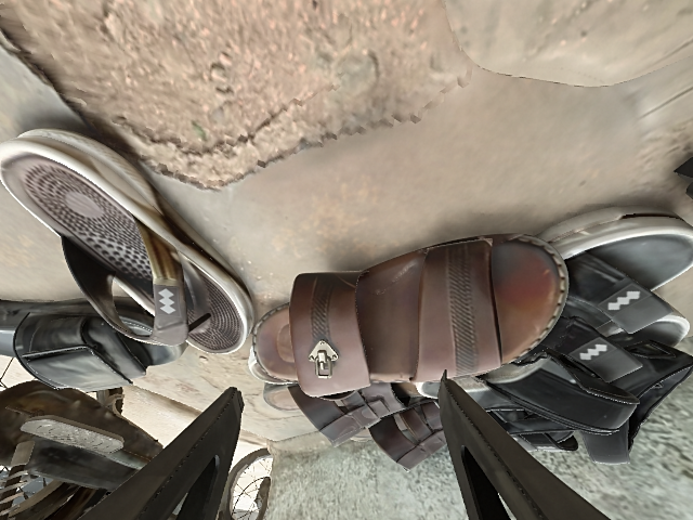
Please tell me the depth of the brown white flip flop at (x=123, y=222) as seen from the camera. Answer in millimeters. The scene depth at the brown white flip flop at (x=123, y=222) is 204 mm.
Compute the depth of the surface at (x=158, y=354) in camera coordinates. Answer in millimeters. The scene depth at the surface at (x=158, y=354) is 331 mm.
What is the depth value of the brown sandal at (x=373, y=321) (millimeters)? The brown sandal at (x=373, y=321) is at a depth of 239 mm.
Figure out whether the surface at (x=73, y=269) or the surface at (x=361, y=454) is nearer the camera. For the surface at (x=361, y=454) versus the surface at (x=73, y=269), closer to the camera is the surface at (x=73, y=269).
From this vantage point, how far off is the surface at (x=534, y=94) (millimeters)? The camera sees the surface at (x=534, y=94) at a depth of 162 mm.
